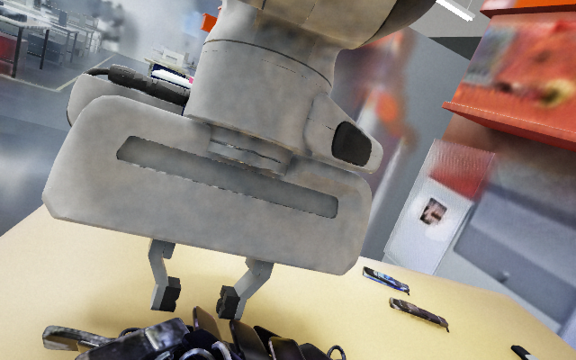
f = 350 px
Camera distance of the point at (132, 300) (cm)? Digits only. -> 27.1
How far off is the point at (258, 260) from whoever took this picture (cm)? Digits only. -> 23.7
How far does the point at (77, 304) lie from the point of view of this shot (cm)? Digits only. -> 24.8
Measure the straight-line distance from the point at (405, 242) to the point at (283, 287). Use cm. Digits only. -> 101.0
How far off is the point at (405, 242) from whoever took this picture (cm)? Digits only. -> 127.3
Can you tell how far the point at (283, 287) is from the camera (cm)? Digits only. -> 36.5
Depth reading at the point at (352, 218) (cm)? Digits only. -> 24.7
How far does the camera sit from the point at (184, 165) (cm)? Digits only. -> 20.8
